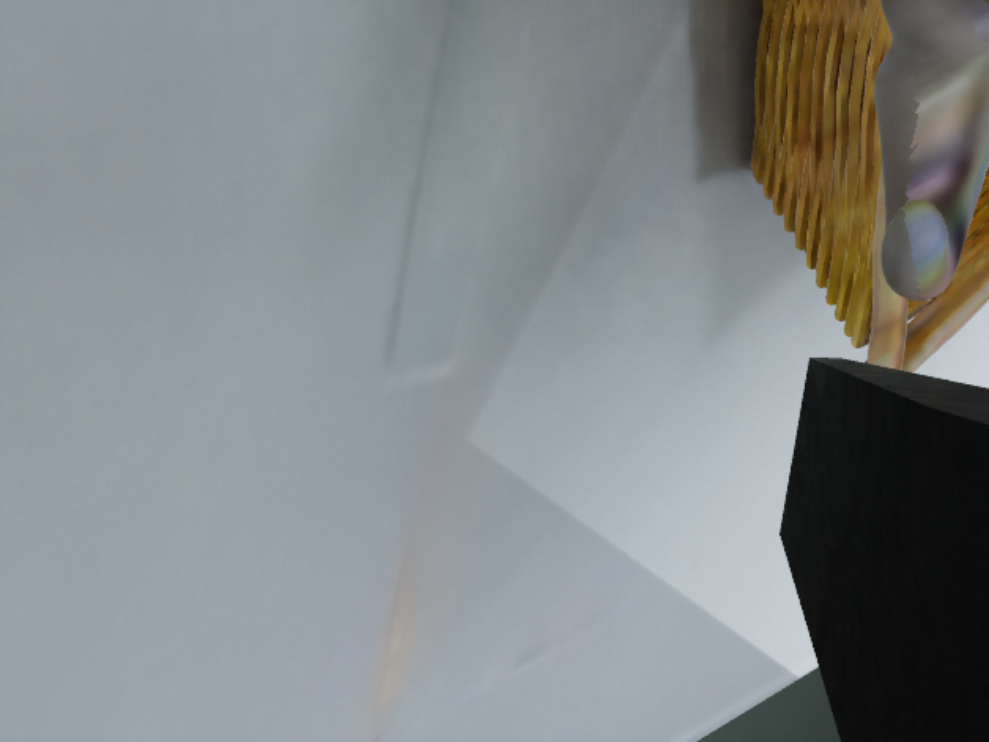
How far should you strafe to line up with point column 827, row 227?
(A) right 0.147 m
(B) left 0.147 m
A
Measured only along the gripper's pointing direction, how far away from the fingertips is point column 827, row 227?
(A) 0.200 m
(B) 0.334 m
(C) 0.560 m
B
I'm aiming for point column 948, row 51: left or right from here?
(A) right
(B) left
A
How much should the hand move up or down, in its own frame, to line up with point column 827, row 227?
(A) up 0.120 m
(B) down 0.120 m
B
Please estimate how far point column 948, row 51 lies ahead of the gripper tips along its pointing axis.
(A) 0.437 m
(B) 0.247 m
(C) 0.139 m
C
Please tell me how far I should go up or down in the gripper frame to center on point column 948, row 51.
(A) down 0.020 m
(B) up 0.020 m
A
